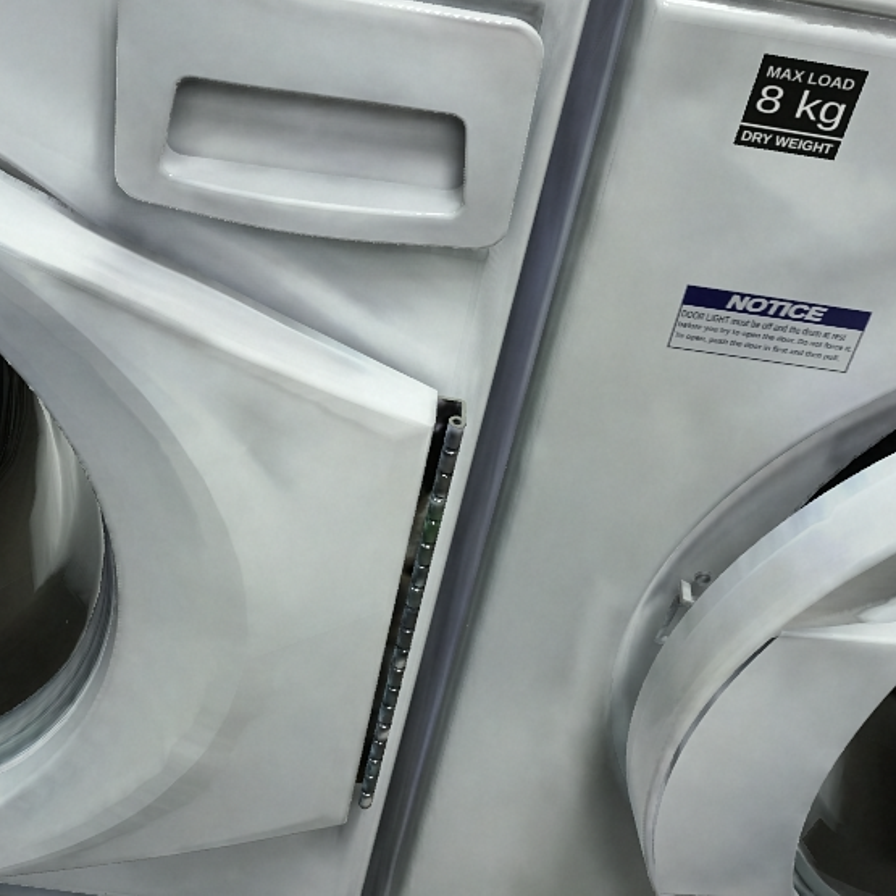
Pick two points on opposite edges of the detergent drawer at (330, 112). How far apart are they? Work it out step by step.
True size ≈ 13.8 cm
Opposite edges: (116, 76), (524, 146)
Size in pixels = sqrt((524 - 116)^2 + (146 - 76)^2) = 414 px
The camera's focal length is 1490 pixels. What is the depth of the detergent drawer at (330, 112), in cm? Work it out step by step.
Depth = focal length * true size / size in pixels = 1490 * 13.8 / 414 = 49.7 cm
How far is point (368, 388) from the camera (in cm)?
56.0
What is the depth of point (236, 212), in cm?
52.3
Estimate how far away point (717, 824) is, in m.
0.65
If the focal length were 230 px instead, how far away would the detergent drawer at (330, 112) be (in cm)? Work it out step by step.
Depth = focal length * true size / size in pixels = 230 * 13.8 / 414 = 7.7 cm
